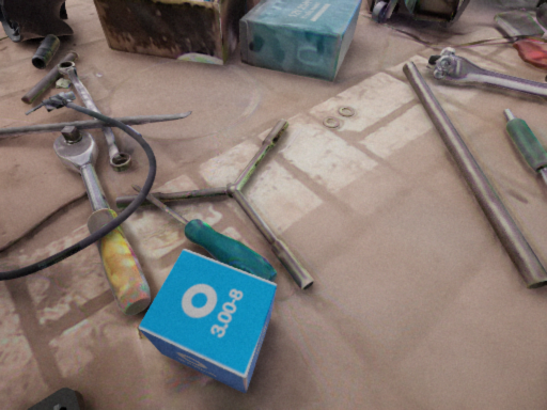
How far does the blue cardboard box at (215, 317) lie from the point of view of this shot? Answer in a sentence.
The distance between the lens and the blue cardboard box at (215, 317) is 200 millimetres.

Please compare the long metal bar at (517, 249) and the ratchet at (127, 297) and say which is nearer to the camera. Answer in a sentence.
Between the long metal bar at (517, 249) and the ratchet at (127, 297), the one more in the foreground is the ratchet.

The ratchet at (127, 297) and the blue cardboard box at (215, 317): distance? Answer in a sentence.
The estimated distance from the blue cardboard box at (215, 317) to the ratchet at (127, 297) is 94 millimetres.

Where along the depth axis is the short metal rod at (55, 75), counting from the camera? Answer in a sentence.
The distance between the lens and the short metal rod at (55, 75) is 491 millimetres.

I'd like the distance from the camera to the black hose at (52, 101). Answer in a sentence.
The range from the camera to the black hose at (52, 101) is 418 millimetres.

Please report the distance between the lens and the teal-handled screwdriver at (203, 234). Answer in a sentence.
The camera is separated from the teal-handled screwdriver at (203, 234) by 294 millimetres.

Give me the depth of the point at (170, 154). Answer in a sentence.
The point at (170, 154) lies at roughly 398 millimetres from the camera.

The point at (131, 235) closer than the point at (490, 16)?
Yes.

